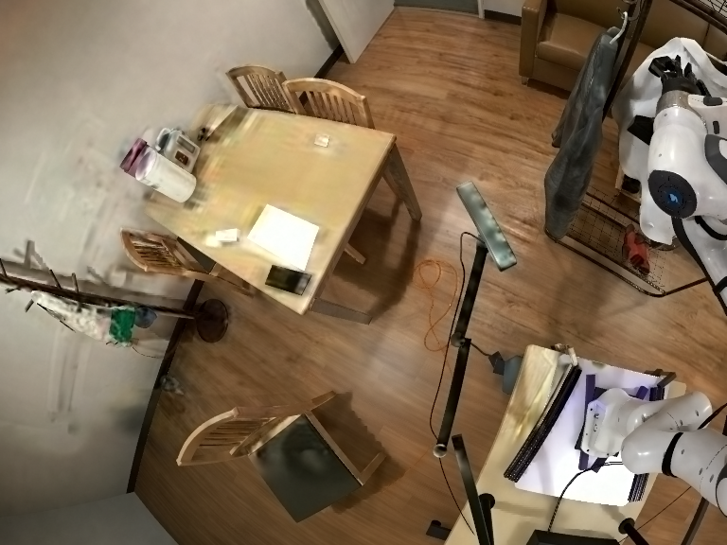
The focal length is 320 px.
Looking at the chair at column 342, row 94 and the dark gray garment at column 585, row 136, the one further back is the chair.
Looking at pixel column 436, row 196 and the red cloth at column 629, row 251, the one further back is pixel column 436, row 196.
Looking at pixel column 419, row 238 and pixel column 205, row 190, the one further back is pixel column 419, row 238.
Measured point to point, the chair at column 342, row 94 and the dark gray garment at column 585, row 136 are 0.96 m apart.
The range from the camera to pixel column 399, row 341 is 1.76 m.
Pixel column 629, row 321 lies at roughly 1.36 m from the camera.
